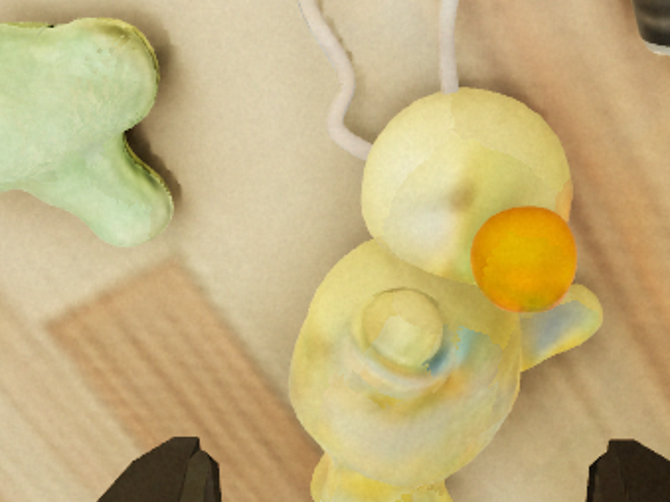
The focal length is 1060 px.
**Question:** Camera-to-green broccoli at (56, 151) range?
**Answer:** Around 0.148 m.

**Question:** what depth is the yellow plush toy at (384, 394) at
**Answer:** 0.150 m or so.

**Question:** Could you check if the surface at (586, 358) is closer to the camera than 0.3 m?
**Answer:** yes

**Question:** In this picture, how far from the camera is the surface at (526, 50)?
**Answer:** It's roughly 0.164 m from the lens.

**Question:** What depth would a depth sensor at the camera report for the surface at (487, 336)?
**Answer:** The depth is 0.155 m.

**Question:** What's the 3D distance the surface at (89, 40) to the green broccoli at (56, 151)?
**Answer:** 0.016 m or so.

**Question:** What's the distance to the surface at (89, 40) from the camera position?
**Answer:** 0.148 m from the camera.

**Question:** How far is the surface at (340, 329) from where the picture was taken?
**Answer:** Somewhere near 0.154 m.

